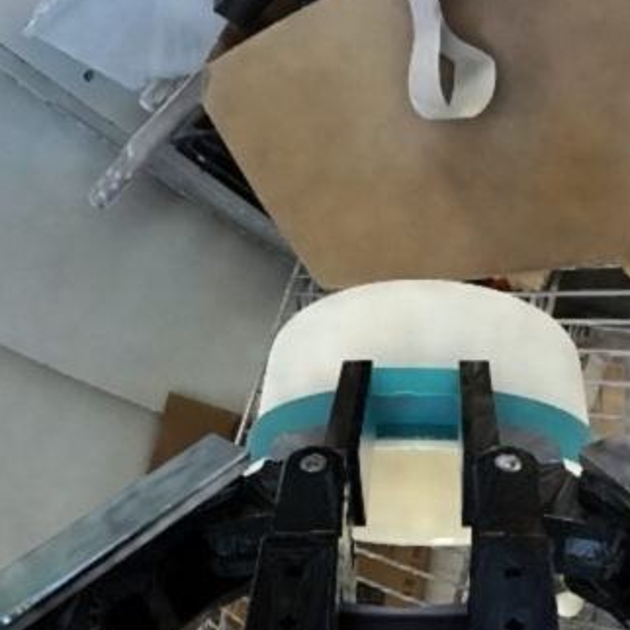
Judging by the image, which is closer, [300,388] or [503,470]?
[503,470]

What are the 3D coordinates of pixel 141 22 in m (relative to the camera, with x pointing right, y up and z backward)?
(-0.238, 0.366, -0.697)

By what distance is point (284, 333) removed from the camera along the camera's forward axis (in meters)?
0.206

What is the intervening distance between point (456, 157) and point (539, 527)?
30.7 centimetres

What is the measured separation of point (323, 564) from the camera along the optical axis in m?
0.081

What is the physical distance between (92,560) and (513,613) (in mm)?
61

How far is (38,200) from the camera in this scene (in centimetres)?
99.9

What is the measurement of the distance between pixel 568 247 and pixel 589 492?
0.991 feet

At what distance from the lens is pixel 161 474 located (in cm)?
10.3

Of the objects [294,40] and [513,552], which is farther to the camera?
[294,40]

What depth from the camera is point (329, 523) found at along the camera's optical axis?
94 millimetres

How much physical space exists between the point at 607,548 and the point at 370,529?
6.60 inches

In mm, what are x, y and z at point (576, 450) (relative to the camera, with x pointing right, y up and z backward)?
(74, -41, -160)

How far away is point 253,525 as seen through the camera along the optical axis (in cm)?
10.5

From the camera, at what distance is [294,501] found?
9.9 centimetres

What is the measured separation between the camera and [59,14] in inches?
28.52

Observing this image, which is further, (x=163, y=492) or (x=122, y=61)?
(x=122, y=61)
